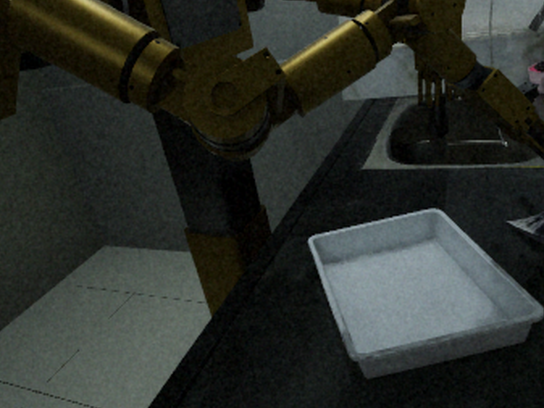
1. Let me know whether the white plastic tray near (405,318) is farther from the camera than 35 centimetres.
Yes.
2. What is the direct line distance between pixel (391,289) and the white plastic tray near (405,318)?
Taking depth into account, pixel (391,289) and the white plastic tray near (405,318) are 7 centimetres apart.
3. How far is pixel (391,289) from me, looking through this camera?
The depth of pixel (391,289) is 69 centimetres.
